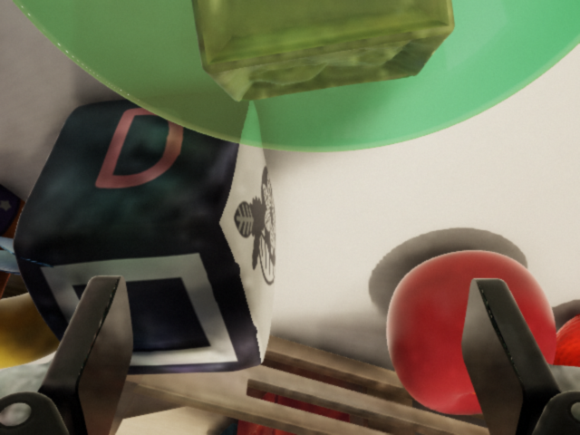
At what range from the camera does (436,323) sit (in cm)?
28.1

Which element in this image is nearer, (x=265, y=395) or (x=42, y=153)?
(x=42, y=153)

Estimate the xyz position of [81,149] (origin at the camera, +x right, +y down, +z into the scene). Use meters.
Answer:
(-0.076, -0.025, 0.246)

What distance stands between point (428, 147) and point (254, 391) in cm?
20.7

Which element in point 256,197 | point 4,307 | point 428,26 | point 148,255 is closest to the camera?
point 428,26

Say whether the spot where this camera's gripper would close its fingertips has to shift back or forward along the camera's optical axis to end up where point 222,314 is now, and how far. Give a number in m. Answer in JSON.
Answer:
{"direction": "forward", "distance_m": 0.080}

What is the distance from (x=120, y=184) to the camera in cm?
22.9

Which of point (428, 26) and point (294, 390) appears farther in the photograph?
point (294, 390)

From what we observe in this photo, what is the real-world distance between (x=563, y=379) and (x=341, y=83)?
0.103 m

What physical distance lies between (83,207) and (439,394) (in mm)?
164

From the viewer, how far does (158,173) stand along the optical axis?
23.1cm

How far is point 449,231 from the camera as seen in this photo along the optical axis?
1.029ft

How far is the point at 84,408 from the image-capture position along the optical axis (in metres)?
0.117

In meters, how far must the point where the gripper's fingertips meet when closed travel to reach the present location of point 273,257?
0.122

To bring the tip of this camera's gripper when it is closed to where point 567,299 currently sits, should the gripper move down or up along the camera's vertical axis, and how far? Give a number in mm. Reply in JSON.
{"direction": "down", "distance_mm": 25}

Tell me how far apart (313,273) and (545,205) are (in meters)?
0.114

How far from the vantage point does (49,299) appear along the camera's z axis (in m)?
0.233

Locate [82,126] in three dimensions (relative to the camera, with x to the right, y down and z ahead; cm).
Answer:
(-7.9, -3.5, 25.7)

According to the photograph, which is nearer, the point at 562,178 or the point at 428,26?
the point at 428,26

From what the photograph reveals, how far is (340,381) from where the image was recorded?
1.315 feet

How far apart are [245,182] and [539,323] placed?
0.139 m

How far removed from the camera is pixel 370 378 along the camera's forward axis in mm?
382

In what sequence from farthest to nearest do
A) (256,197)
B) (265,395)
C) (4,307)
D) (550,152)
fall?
1. (265,395)
2. (4,307)
3. (550,152)
4. (256,197)

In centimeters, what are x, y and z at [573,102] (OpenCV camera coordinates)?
(11.0, -4.5, 26.2)

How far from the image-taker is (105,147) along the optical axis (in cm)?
24.5

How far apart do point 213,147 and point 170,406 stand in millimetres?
158

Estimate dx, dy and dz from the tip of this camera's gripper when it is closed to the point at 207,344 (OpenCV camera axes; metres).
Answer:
(-0.032, 0.030, 0.090)
